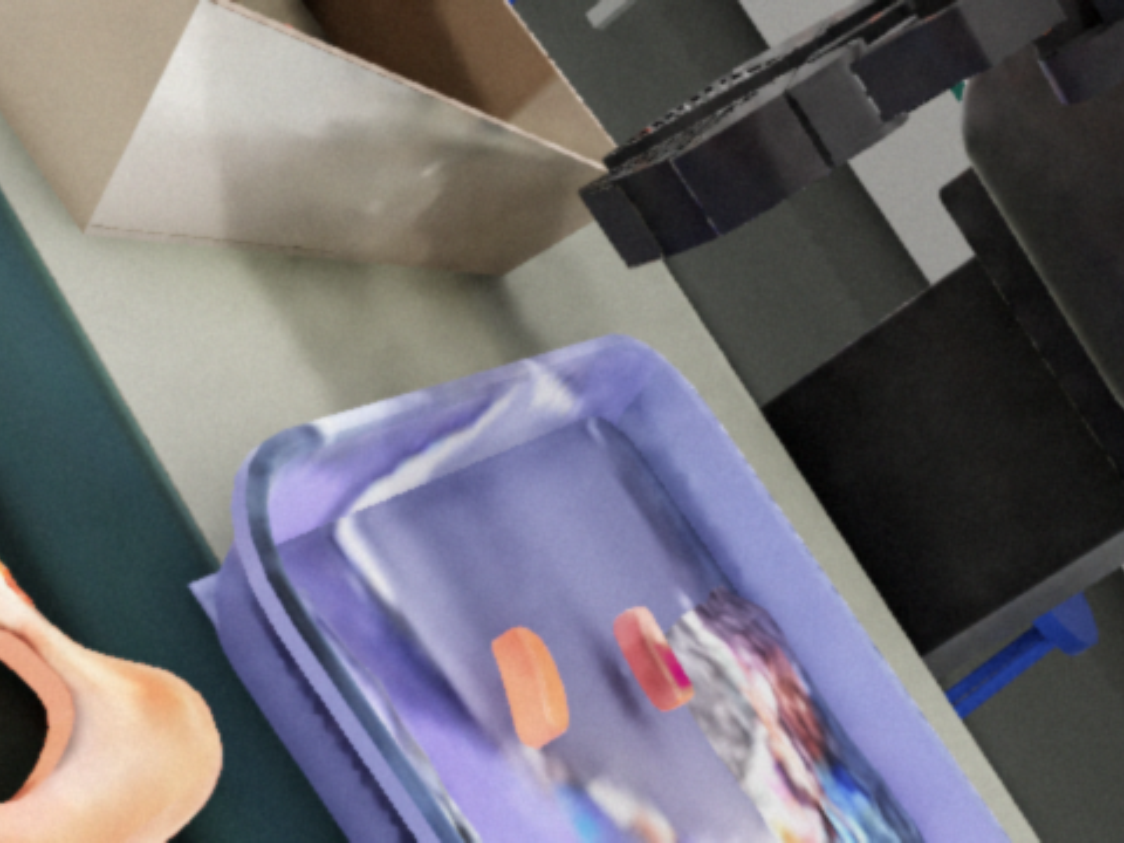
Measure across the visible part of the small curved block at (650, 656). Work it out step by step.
Actual size ≈ 3.3 cm
Edges: (624, 611), (679, 706)
Size in pixels = sqrt((679 - 624)^2 + (706 - 611)^2) = 110 px
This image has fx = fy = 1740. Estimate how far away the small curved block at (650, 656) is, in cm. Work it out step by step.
Depth = focal length * actual size / size in pixels = 1740 * 3.3 / 110 = 52.2 cm
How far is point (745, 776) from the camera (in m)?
0.57
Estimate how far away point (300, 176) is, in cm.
50.5
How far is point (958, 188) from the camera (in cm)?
78.2
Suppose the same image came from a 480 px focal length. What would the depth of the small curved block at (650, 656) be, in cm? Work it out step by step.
Depth = focal length * actual size / size in pixels = 480 * 3.3 / 110 = 14.4 cm
